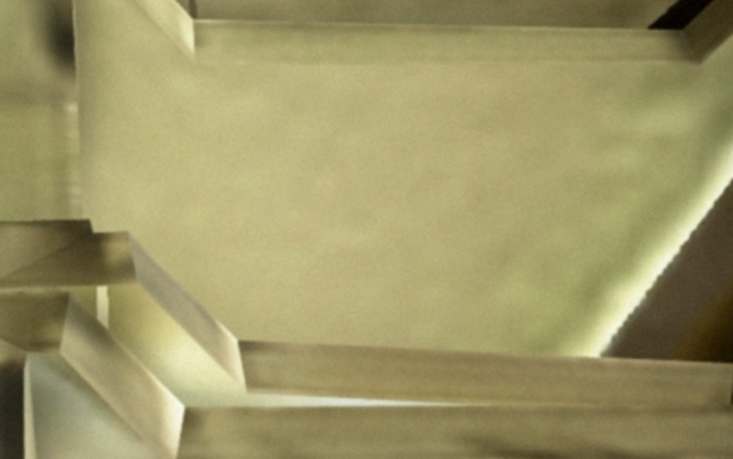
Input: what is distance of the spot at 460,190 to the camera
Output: ~55.2 cm
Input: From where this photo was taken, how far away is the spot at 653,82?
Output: ~54.9 cm
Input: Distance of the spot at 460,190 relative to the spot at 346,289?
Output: ~1.5 cm
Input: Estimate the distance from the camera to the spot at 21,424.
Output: ~45.2 cm
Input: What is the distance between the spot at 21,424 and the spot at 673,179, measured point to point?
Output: ~11.7 cm
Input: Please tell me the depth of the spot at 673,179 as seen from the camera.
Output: ~55.3 cm
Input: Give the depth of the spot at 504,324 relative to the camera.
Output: ~55.7 cm
